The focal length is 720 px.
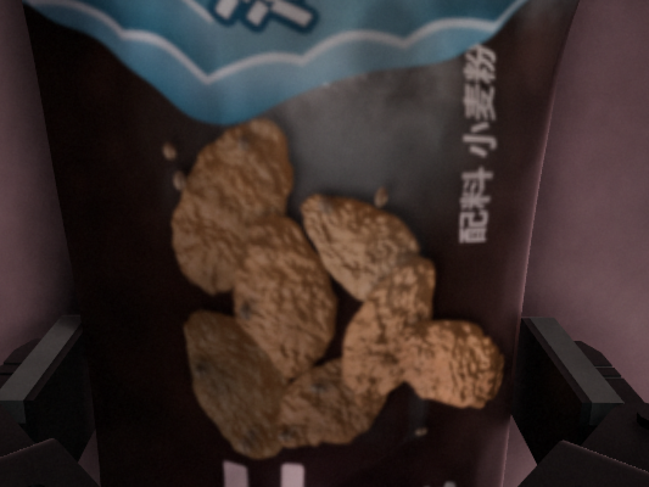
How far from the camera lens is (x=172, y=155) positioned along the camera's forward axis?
114mm

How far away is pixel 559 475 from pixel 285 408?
0.05 metres

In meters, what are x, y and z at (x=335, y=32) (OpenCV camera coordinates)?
(0.002, -0.032, 0.109)

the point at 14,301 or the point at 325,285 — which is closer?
the point at 325,285

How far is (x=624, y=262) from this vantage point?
15.1cm

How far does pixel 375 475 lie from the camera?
0.13 meters

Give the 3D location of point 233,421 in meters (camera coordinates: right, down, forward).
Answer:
(-0.016, 0.032, 0.126)

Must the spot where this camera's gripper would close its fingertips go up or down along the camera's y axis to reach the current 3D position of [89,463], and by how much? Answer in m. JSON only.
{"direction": "down", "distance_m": 0.027}

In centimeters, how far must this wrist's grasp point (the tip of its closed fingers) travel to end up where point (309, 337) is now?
3.6

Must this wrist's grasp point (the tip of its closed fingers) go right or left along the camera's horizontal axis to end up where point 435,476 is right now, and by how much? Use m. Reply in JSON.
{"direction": "right", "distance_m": 0.024}

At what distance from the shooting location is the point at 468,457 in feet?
0.44

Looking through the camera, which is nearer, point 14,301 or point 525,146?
point 525,146

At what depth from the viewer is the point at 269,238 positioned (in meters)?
0.11

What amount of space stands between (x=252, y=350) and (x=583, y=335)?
0.08 m

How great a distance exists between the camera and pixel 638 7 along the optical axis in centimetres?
13.6

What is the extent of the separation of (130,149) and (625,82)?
0.309 feet

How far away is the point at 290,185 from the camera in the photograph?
11.1cm

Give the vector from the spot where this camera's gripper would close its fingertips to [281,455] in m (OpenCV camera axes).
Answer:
(-0.004, 0.016, -0.028)

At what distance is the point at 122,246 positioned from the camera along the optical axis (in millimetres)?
122

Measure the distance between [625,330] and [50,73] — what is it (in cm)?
12.6

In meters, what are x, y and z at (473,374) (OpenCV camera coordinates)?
(0.027, 0.023, 0.129)

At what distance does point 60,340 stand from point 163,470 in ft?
0.10

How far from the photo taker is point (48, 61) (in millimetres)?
119

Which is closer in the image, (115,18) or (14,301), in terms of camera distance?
(115,18)

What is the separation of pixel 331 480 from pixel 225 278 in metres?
0.04
